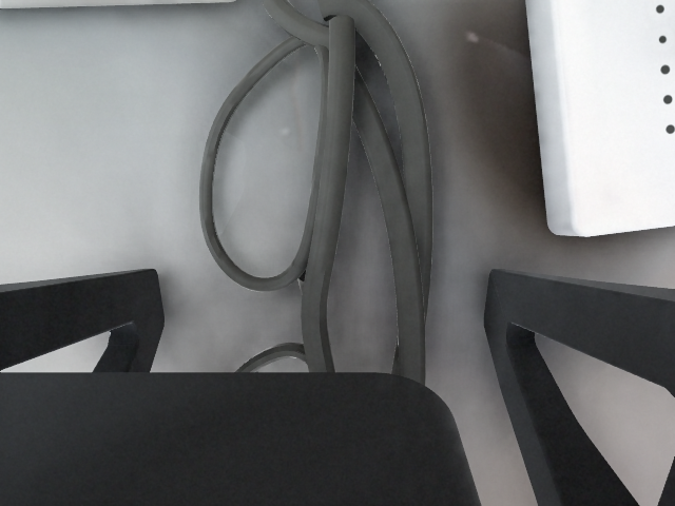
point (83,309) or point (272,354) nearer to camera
Point (83,309) is in front.

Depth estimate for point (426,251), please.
It's roughly 10.4 centimetres from the lens.

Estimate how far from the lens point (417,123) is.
It's about 10.1 centimetres away.

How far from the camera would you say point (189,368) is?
About 11.8 centimetres.

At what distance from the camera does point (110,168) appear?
Maybe 11.5 centimetres.

